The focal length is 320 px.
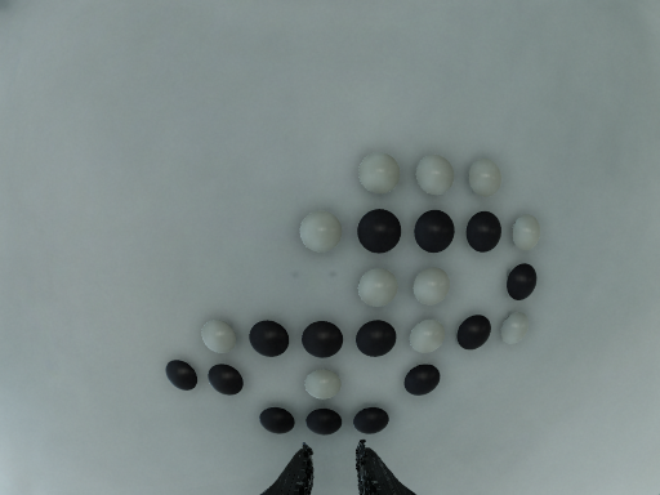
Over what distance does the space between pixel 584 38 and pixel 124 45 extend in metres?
0.255

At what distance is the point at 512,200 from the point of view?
0.424 ft

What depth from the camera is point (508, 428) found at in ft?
0.491

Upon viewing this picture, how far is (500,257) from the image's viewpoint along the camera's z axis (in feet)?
0.437

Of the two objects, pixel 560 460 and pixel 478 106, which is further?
pixel 560 460

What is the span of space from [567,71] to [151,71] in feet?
0.699

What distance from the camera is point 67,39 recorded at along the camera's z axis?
0.371 ft

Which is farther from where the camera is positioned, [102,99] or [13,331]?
[13,331]

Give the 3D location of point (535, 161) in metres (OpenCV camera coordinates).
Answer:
(0.098, -0.041, 0.126)

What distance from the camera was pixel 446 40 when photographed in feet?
0.387

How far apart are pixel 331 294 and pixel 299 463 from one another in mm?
71

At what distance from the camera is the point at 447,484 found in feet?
0.513

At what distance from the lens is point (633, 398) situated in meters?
0.152

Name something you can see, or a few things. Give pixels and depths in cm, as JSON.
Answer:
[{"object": "white go stone", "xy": [215, 335], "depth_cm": 13.2}, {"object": "black go stone", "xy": [374, 228], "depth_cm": 12.5}]

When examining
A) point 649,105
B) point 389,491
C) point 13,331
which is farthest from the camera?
point 13,331

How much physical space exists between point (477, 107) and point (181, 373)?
0.616 feet

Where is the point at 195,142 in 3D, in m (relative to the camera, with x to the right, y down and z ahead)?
(-0.059, -0.046, 0.125)

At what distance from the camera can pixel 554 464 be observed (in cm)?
15.8
